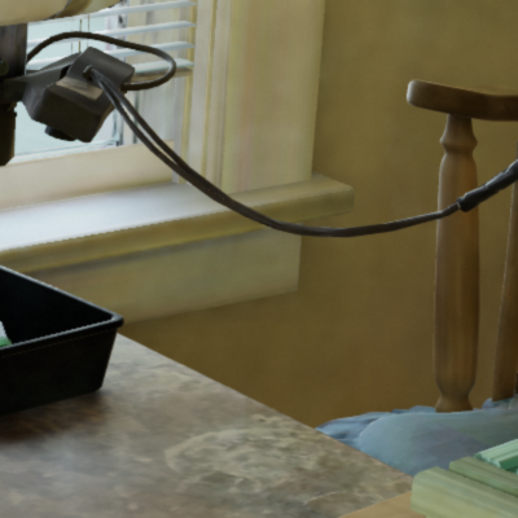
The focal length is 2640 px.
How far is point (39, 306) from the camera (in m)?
1.768
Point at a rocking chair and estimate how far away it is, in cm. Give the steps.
Location: (452, 381)
Edge pixels: (434, 309), (480, 309)
Apparent size = 480 - 434 = 46 px
Actual size ≈ 3.5 cm
Depth = focal length · actual size / apparent size = 2640 · 3.5 / 46 = 200.9 cm
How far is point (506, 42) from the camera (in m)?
2.507
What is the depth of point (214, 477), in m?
1.596
